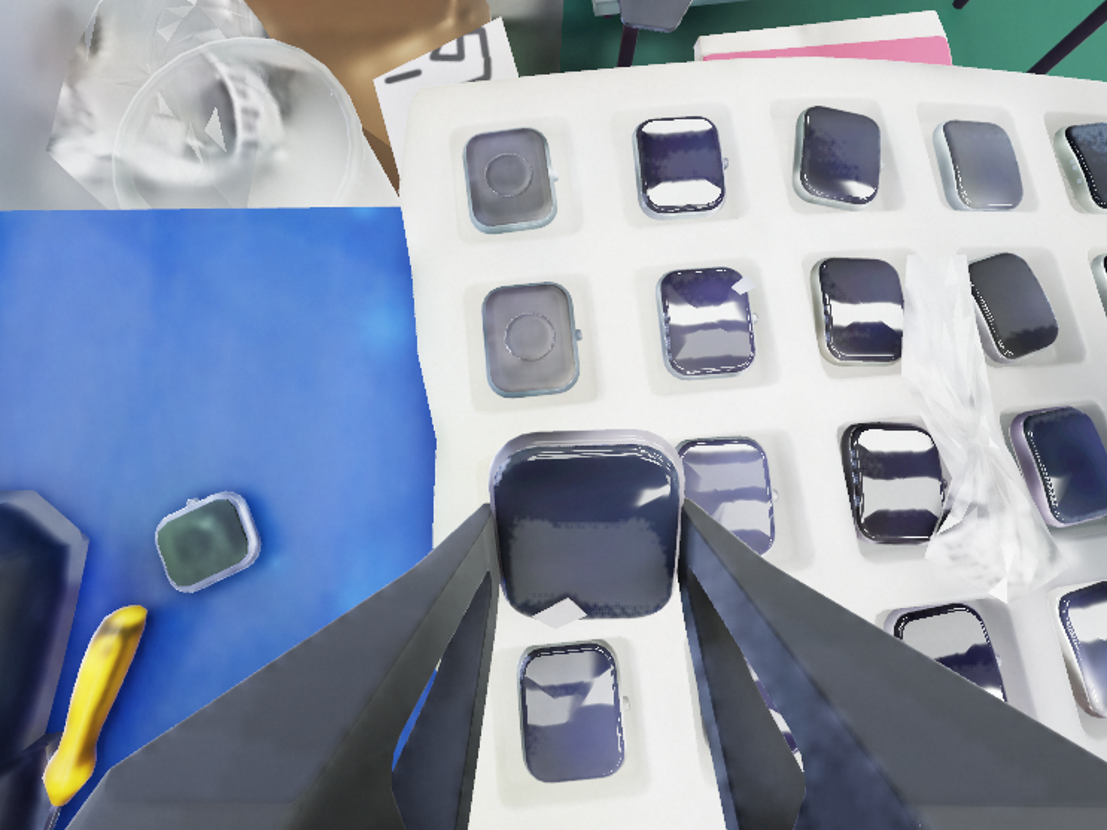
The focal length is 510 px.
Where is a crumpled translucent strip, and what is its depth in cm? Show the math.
Location: (945, 371)
Edges: (905, 284), (1010, 602)
Size in the image = √((1010 - 905)² + (602 - 284)²) = 335 px
Real size ≈ 13.4 cm
Depth = focal length · real size / size in the image = 510 · 13.4 / 335 = 20.4 cm
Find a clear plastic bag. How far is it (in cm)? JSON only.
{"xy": [173, 0], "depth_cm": 48.7}
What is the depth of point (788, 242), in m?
0.223
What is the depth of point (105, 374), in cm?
26.4
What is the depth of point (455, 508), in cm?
20.4
